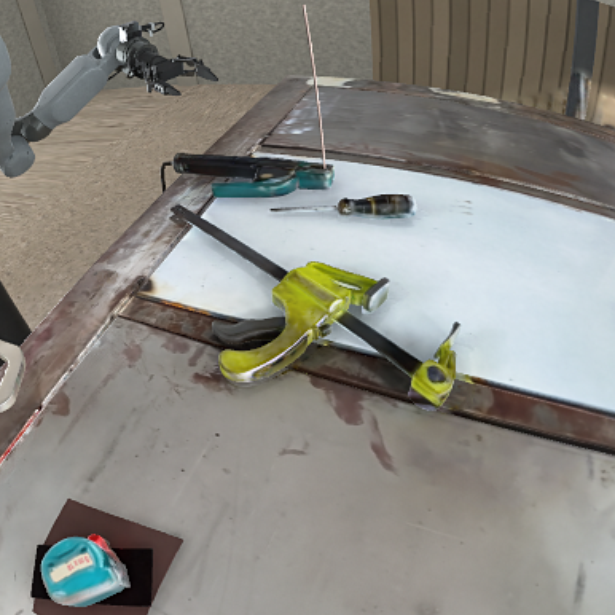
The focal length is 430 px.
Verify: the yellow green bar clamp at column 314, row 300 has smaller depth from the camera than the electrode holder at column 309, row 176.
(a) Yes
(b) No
a
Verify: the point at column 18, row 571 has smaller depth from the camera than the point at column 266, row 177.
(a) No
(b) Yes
b
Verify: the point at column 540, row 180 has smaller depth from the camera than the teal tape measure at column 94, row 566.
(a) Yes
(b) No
b
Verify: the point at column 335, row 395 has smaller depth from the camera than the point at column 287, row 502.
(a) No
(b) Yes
a
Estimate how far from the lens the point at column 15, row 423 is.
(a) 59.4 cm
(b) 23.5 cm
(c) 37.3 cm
c
